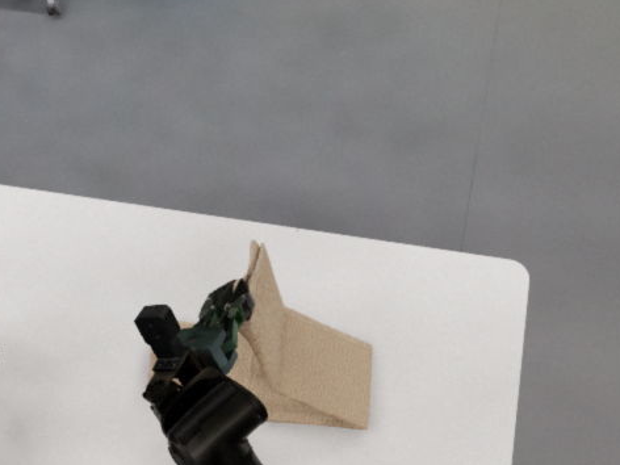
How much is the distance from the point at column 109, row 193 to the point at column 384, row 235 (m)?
0.8
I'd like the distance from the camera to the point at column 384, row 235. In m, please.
2.9
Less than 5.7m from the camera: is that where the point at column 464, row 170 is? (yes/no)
yes
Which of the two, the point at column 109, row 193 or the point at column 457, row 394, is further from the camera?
point at column 109, row 193
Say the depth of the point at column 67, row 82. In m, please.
3.1
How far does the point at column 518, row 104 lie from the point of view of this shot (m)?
3.1
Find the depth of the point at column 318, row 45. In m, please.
3.2
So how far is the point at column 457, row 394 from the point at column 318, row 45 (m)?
1.6
